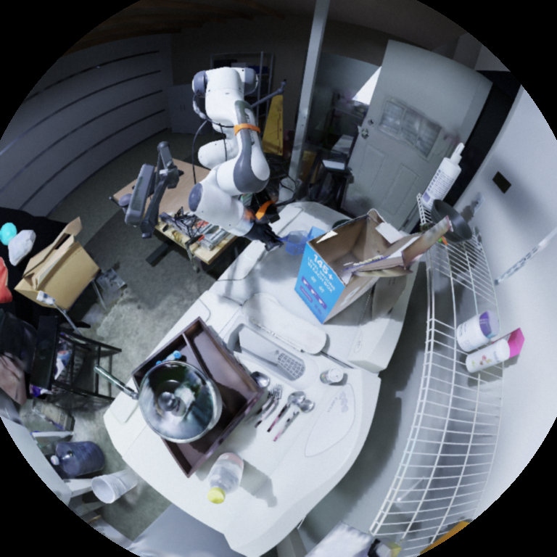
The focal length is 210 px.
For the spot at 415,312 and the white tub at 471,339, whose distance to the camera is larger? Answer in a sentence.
The spot at 415,312 is further away.
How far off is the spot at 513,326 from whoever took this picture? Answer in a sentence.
It's roughly 0.356 meters from the lens.
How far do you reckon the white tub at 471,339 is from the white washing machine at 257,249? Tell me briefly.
About 0.809 meters, straight-line.
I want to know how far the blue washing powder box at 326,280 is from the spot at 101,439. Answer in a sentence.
I get 2.024 meters.
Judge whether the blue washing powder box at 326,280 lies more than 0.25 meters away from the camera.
Yes
